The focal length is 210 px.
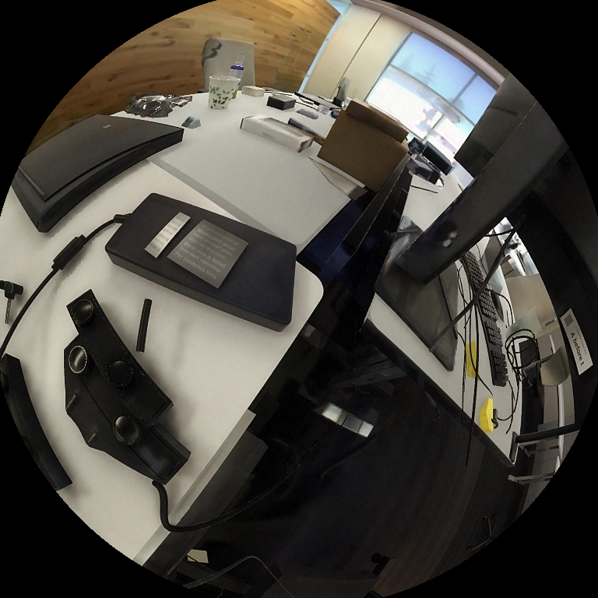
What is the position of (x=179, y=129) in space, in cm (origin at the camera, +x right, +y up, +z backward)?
(-22.0, 31.2, -26.1)

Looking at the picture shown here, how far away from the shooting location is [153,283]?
6.74 inches

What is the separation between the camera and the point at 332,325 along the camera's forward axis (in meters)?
1.16

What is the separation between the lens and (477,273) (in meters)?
0.46

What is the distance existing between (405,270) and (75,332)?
1.398 feet

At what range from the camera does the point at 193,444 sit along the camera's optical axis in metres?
0.13

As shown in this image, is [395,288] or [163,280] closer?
[163,280]

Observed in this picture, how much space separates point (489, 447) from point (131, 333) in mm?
651

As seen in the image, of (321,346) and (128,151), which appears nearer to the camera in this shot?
(128,151)

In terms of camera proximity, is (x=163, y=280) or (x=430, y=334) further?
(x=430, y=334)

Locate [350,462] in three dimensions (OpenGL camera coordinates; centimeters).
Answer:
(26.1, -82.2, -83.7)

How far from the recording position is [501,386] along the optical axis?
1.039 feet

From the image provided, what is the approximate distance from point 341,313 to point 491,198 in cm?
108.0

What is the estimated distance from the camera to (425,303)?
294mm

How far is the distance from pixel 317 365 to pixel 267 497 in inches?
27.44

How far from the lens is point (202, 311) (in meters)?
0.18

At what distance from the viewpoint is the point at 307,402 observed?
3.016ft
